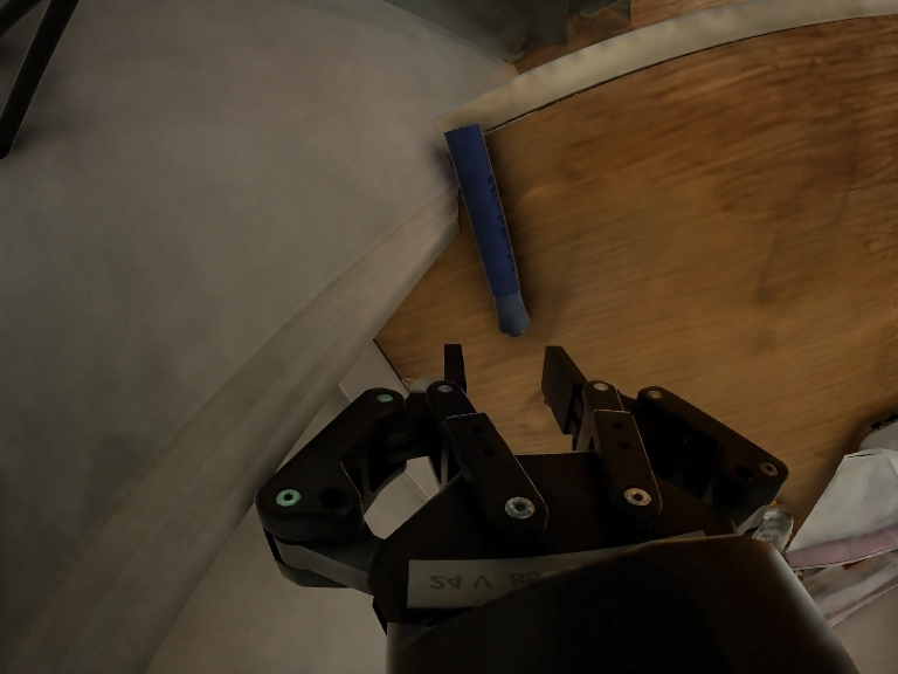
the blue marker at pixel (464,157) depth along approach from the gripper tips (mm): 40
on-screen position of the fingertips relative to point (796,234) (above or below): below
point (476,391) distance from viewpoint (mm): 282
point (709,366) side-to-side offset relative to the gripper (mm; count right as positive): 145
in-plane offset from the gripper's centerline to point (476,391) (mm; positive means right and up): [0, -64]
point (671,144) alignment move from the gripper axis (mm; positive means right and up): [87, 104]
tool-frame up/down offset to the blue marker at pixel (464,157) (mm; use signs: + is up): 89
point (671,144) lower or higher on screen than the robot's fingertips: higher
